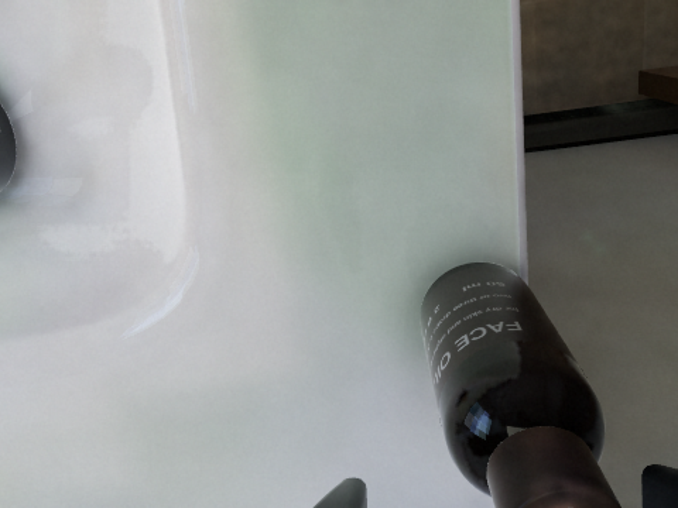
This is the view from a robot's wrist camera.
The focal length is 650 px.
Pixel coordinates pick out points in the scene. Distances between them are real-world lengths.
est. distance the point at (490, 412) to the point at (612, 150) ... 80cm.
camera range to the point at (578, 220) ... 62cm.
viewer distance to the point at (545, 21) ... 101cm.
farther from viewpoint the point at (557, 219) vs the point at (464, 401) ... The point at (557, 219).
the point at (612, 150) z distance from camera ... 86cm.
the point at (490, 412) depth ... 14cm.
